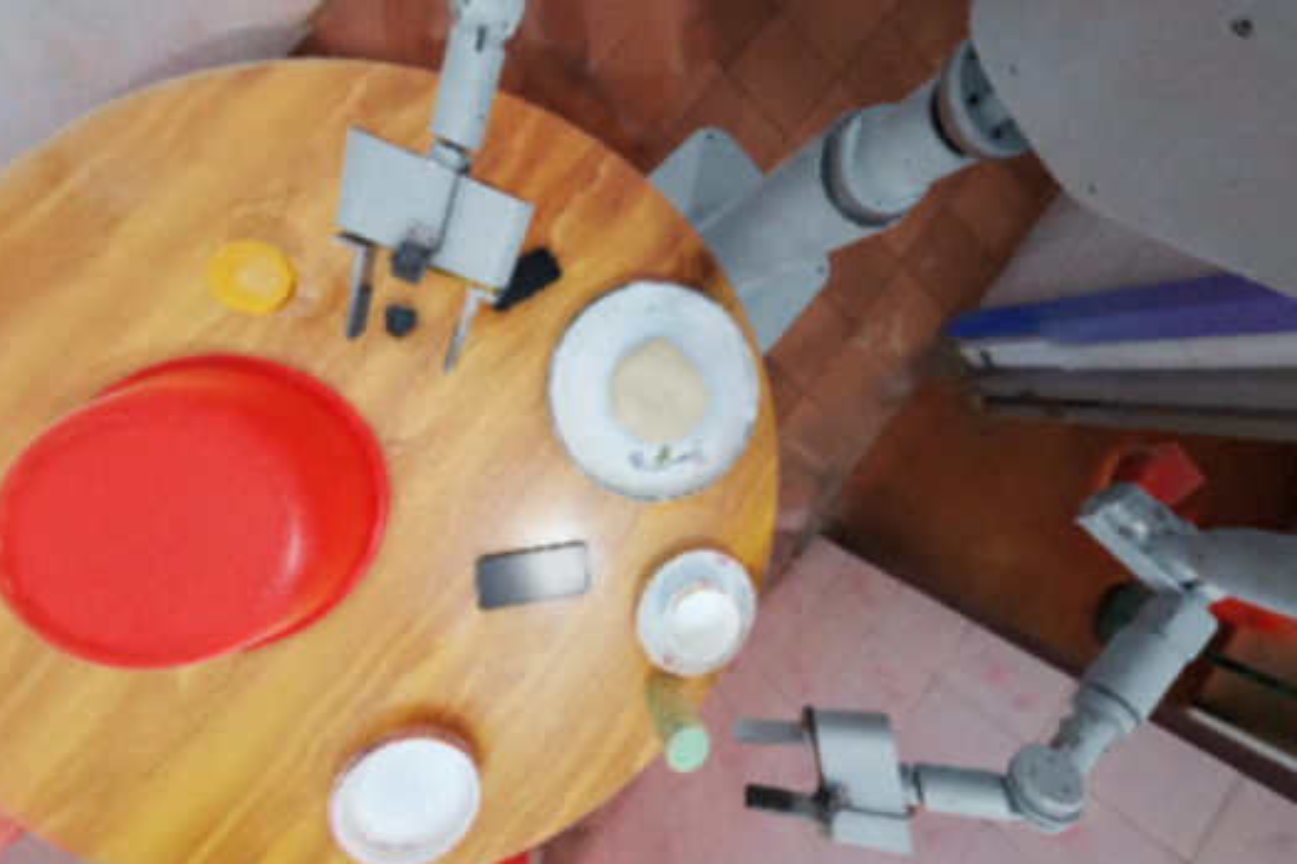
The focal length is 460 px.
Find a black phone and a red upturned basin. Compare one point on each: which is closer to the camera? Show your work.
Black phone: at (491, 585), depth: about 68.0 cm
Red upturned basin: at (256, 550), depth: about 50.4 cm
Compare the depths: 50.4 < 68.0
Answer: red upturned basin
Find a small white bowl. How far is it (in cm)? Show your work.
Position in the image: (711, 632)
Opposite edges: (666, 622), (740, 622)
Size in the image = 740 - 666 = 74 px
Real size: about 11.5 cm
Depth = focal length * real size / size in the image = 460 * 11.5 / 74 = 71.5 cm
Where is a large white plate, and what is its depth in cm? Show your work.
Position in the image: (580, 365)
Opposite edges: (653, 282), (653, 502)
Size in the image = 502 - 282 = 220 px
Real size: about 33.8 cm
Depth = focal length * real size / size in the image = 460 * 33.8 / 220 = 70.7 cm
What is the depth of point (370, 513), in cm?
63.1
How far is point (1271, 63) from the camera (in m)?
0.153
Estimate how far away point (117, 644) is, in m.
0.480
